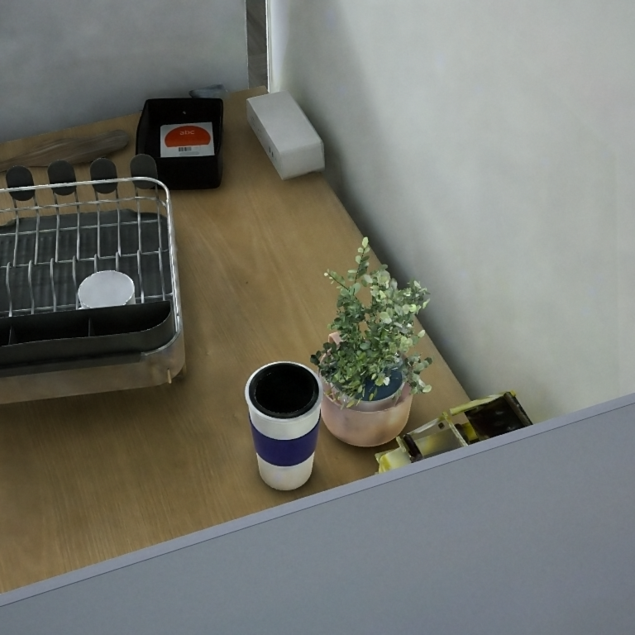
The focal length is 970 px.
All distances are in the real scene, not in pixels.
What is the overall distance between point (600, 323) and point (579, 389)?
4.29 inches

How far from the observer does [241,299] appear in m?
1.433

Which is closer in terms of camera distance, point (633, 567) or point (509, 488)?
point (509, 488)

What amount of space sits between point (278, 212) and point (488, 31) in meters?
0.578

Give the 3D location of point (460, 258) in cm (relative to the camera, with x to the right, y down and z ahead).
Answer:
(19.2, -7.9, 129.5)

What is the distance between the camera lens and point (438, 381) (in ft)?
4.366

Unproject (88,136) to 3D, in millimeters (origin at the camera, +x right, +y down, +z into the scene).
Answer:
(-399, -315, 1684)

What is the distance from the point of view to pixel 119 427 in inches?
50.08

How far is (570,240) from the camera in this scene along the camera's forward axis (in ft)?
3.384

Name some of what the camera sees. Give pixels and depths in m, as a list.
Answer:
- white box (288, 145): 1.600 m
- white travel cup (284, 451): 1.131 m
- dish rack (141, 376): 1.227 m
- green potted plant (358, 378): 1.133 m
- cutlery holder (23, 341): 1.222 m

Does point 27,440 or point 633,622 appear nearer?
point 633,622

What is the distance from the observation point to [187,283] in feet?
4.776

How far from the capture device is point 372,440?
122.7 cm

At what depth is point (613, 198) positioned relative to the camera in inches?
36.98

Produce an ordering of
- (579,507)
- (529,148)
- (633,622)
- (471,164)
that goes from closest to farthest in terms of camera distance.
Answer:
(579,507), (633,622), (529,148), (471,164)

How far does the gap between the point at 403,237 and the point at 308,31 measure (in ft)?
1.326

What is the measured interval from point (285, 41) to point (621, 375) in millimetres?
972

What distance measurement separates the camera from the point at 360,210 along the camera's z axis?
1.604 metres
